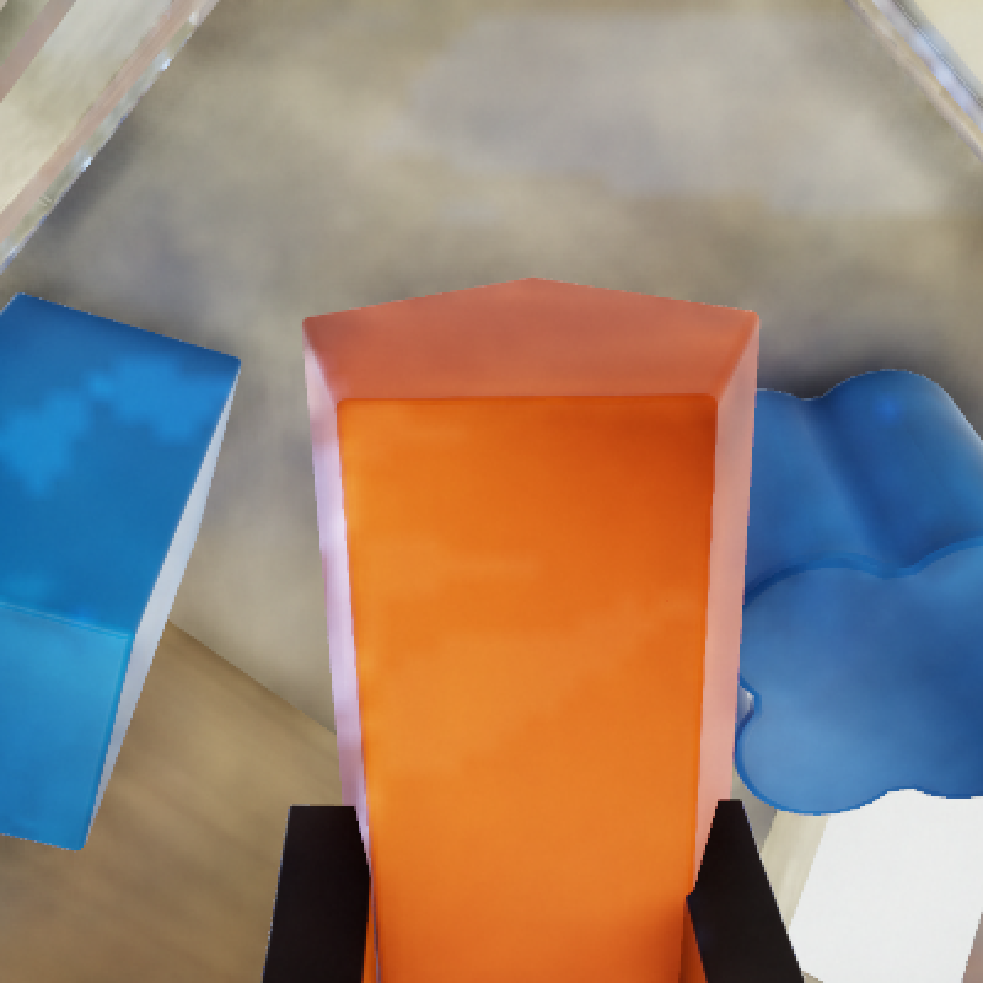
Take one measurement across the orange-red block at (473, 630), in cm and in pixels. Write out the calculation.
Actual size ≈ 3.5 cm
Opposite edges: (327, 630), (739, 630)
Apparent size = 739 − 327 = 412 px
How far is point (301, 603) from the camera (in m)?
0.179
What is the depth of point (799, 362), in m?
0.158
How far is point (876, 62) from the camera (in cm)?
13.9
